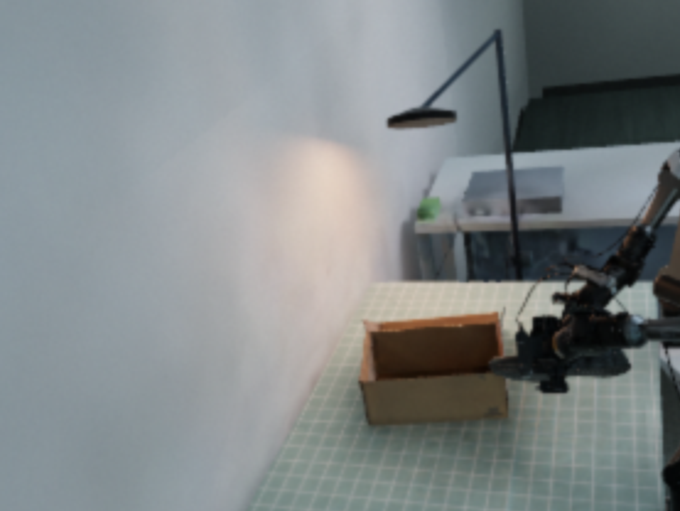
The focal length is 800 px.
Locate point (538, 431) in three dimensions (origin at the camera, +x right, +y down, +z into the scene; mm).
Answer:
(425, 377, 1747)

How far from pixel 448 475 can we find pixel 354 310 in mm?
784

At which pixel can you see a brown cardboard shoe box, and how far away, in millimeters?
(411, 359), 2005 millimeters

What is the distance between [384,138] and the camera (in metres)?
2.687

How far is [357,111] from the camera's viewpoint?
7.962ft

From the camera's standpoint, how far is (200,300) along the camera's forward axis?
1526 millimetres

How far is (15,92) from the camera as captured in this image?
1.068 metres

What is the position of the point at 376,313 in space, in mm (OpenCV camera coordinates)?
(105, 166, 2317)

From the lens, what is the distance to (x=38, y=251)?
110.4 centimetres

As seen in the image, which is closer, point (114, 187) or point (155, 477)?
point (114, 187)

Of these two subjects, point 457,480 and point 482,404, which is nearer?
point 457,480

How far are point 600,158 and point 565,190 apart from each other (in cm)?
30.5

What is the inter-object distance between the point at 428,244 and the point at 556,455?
1.234m

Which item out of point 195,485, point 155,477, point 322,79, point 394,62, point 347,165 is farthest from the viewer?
point 394,62

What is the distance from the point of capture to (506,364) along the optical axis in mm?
1649

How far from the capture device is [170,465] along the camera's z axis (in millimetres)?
1418

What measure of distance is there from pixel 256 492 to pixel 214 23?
0.982 meters

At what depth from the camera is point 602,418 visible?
1754 mm
